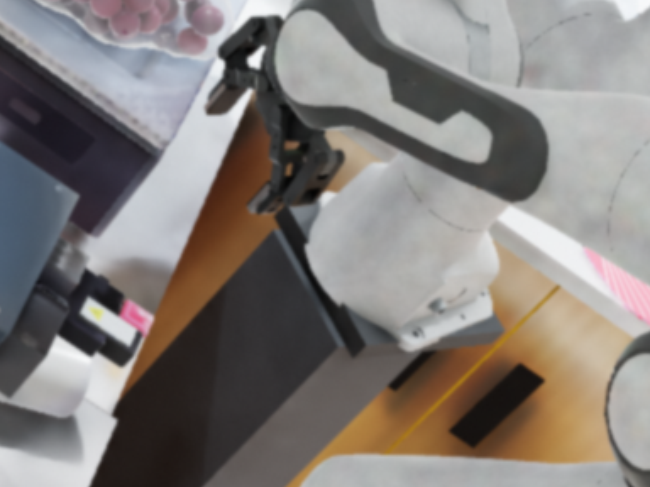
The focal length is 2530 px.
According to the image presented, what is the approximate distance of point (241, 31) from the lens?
6.421 feet

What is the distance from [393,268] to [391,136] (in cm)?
74.5

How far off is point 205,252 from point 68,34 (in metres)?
0.649

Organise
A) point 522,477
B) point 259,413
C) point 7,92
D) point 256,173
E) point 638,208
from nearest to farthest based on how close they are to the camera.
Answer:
point 638,208 < point 522,477 < point 7,92 < point 259,413 < point 256,173

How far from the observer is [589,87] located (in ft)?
7.225

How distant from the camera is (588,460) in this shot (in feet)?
9.449

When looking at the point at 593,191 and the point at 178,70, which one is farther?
the point at 178,70

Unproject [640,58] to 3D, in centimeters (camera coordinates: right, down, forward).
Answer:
(27.5, -16.2, 221.1)

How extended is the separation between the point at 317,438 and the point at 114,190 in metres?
0.469

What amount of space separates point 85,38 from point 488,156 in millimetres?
715

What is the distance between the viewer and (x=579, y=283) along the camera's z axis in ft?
8.934

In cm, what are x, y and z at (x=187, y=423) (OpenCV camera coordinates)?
(-14.0, 18.2, 256.3)

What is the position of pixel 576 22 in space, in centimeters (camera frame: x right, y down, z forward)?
(22.2, -19.5, 223.5)

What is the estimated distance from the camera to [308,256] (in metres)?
2.436

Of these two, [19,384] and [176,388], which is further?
[176,388]

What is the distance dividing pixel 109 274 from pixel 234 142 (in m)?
0.476

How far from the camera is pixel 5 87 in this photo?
219.8 cm

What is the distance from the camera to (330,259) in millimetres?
2418

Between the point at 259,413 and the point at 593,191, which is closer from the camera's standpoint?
the point at 593,191

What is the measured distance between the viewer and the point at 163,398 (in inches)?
101.84

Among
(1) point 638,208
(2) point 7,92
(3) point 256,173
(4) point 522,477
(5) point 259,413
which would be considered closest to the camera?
(1) point 638,208

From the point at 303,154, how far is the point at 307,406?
60.5 cm

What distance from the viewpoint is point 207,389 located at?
8.333ft
